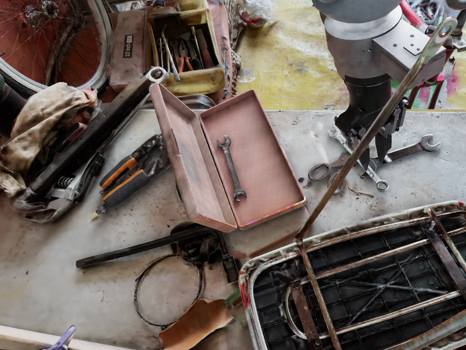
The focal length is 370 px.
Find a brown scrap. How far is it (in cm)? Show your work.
Position in the image: (214, 316)
Opposite edges: (161, 343), (225, 305)
Apparent span = √((225 − 161)² + (343 − 305)²) = 74 px
Physical span ≈ 10.8 cm
Distance = focal length × physical span ÷ apparent span = 370 × 10.8 ÷ 74 = 54.0 cm
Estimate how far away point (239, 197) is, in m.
0.623
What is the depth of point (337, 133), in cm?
63.8
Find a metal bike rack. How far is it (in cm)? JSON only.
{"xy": [301, 322], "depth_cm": 45.8}
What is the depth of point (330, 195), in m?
0.429
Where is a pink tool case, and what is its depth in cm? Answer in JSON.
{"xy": [230, 117], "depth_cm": 69.7}
